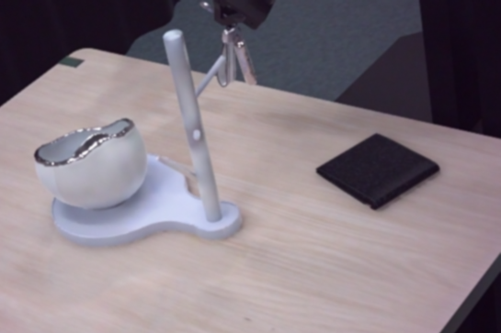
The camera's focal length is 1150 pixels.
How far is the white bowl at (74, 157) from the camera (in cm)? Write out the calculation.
True size ≈ 13.0 cm
Opposite edges: (41, 182), (147, 155)
Size in the image = √((147 − 41)² + (182 − 155)²) = 109 px
Distance = focal length × true size / size in the image = 1150 × 13.0 / 109 = 137.2 cm
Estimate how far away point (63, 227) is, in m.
1.393
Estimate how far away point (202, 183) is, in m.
1.307
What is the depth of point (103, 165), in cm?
133.7
